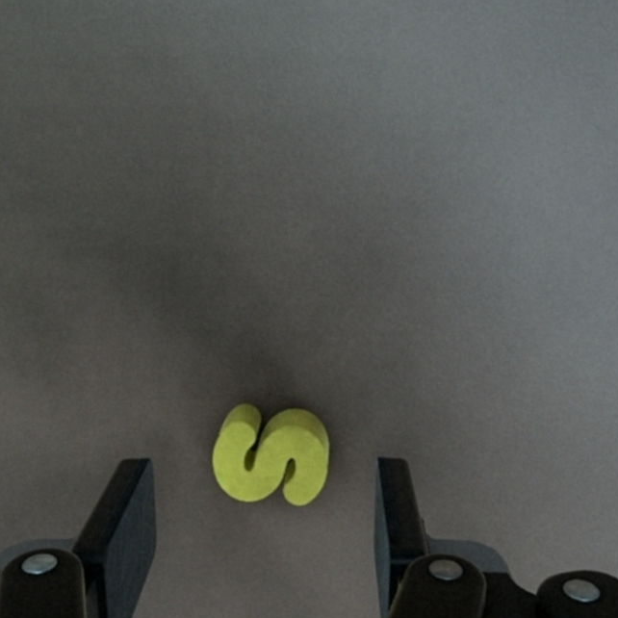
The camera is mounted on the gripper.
Q1. For this image, is the camera closer to the spot at 26,383 or not, when compared with the spot at 555,611? (Y/N)
A1. N

Q2. How far off is the spot at 560,167 from whoever took this picture? Answer in centimeters. Leave out the unit.
A2. 17.5

Q3. Could you estimate how far the spot at 475,10 is from the camera? Answer in centimeters. Leave out the unit.
A3. 16.7

